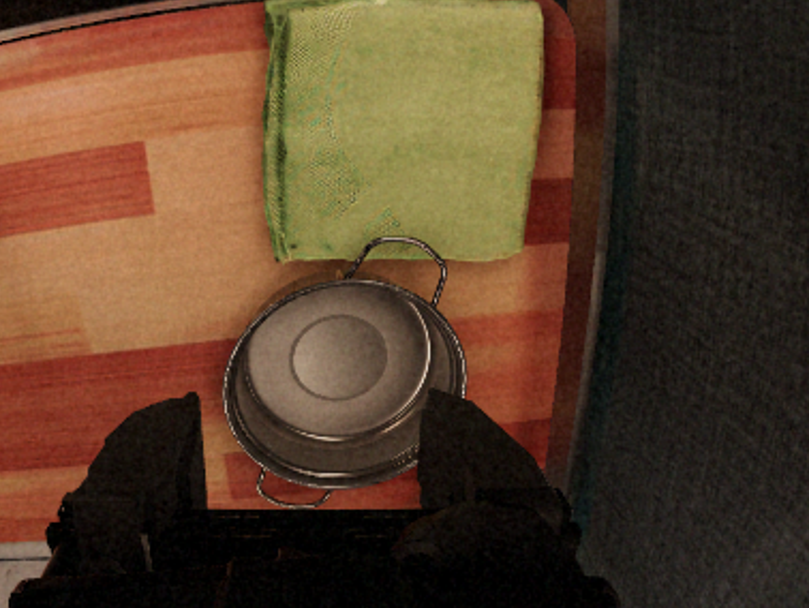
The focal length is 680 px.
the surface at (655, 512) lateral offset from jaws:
6 inches to the right
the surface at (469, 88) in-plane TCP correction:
2 inches to the right, then 3 inches up
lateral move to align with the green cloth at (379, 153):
1 inch to the right
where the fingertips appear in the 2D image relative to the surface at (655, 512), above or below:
above
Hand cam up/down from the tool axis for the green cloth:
up
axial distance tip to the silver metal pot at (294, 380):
5 inches
